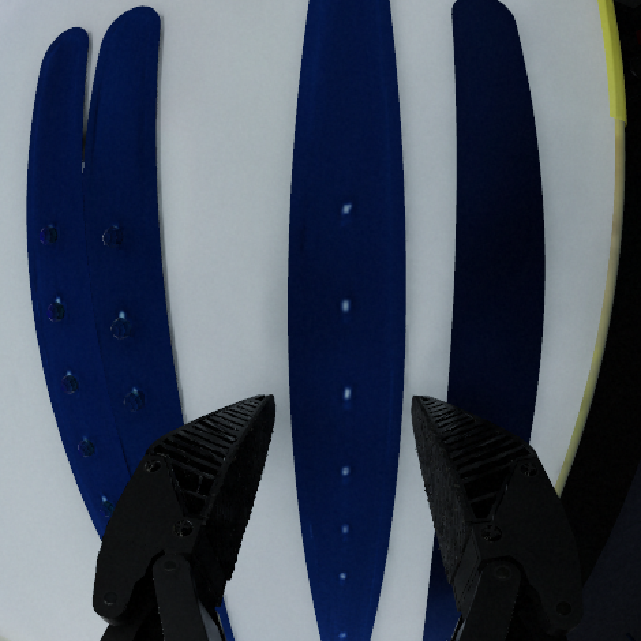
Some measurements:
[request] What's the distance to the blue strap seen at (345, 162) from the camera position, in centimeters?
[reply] Approx. 13.4 cm
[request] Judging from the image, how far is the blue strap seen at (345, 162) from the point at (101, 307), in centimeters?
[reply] Approx. 12.2 cm
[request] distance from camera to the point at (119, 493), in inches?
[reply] Approx. 7.0 in
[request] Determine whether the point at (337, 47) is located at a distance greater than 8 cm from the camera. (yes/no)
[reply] Yes
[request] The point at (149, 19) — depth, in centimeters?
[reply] Approx. 12.6 cm
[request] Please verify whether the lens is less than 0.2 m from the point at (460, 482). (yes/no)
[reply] Yes
